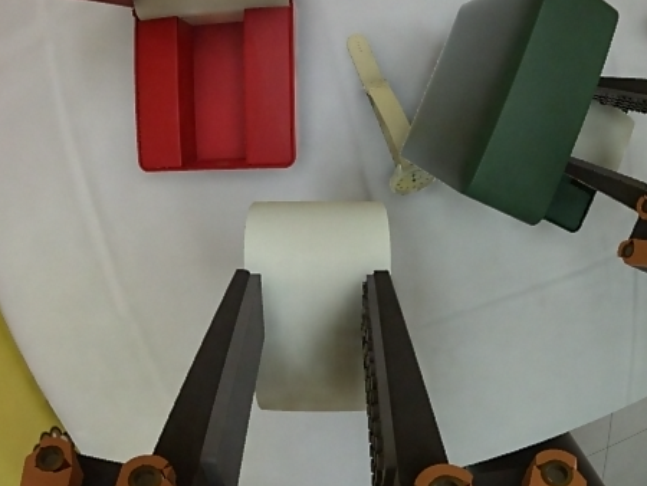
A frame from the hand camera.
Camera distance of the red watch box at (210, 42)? 272 millimeters
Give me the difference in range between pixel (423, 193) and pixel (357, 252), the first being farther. 182 millimeters
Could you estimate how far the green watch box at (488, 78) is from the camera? 159 millimeters
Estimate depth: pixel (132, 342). 349 millimeters
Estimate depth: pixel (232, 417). 85 millimeters
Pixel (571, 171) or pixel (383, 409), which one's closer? pixel (383, 409)
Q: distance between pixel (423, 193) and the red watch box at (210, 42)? 182 millimeters
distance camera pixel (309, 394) 138 millimeters
